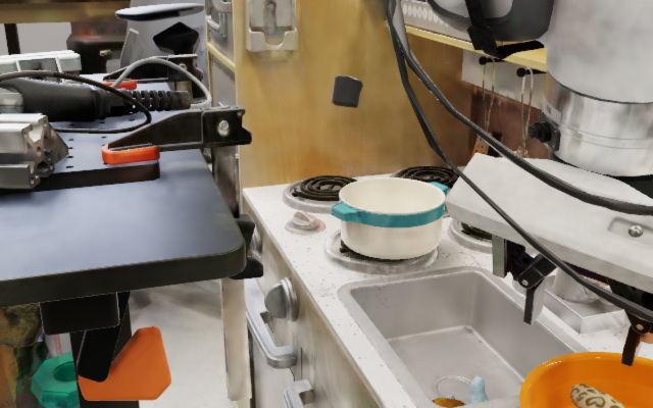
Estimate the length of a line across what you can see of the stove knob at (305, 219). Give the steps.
Real size ≈ 3.4 cm
Endpoints: (291, 219), (317, 219)
Apparent size = 317 - 291 = 26 px
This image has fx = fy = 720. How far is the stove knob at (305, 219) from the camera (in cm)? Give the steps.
Depth = focal length * real size / apparent size = 720 * 3.4 / 26 = 94.2 cm
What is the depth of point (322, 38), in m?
1.065
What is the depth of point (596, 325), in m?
0.704
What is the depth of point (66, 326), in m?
0.439
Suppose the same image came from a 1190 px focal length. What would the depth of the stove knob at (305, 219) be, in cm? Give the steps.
Depth = focal length * real size / apparent size = 1190 * 3.4 / 26 = 155.6 cm
